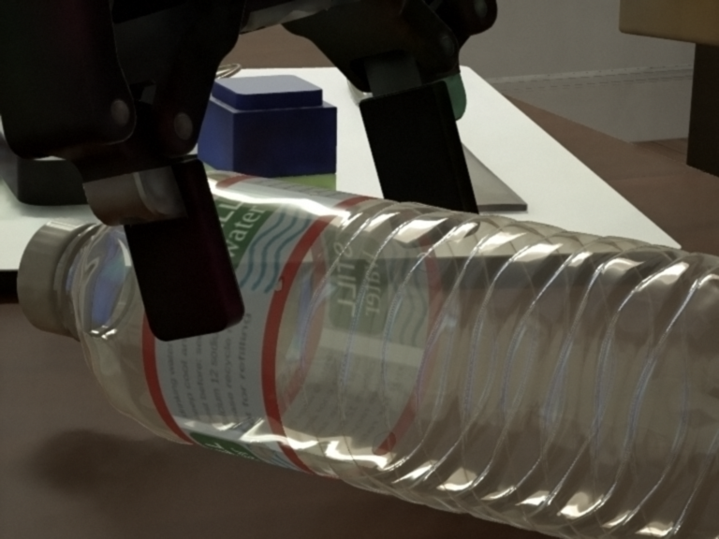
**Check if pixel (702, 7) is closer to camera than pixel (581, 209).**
Nope.

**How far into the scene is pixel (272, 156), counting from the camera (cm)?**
81.6 cm.

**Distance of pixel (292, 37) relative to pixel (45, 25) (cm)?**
62.7 cm.

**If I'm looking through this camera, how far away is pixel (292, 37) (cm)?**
120.9 cm.

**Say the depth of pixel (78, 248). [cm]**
66.9 cm.

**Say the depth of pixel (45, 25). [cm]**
58.5 cm.

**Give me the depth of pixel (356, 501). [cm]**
62.8 cm.

